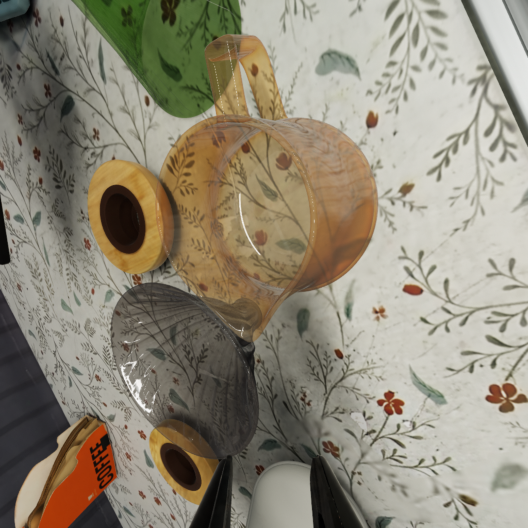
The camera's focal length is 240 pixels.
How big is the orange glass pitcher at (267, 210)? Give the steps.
Real span ≈ 9.9 cm
Edges: (190, 127), (333, 281)
Span in the image = √((333 − 190)² + (281 − 127)²) = 210 px
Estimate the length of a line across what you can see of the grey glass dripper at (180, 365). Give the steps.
Real span ≈ 10.9 cm
Edges: (113, 310), (256, 428)
Span in the image = √((256 − 113)² + (428 − 310)²) = 185 px
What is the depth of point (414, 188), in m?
0.140
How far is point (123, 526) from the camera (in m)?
0.474
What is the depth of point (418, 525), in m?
0.190
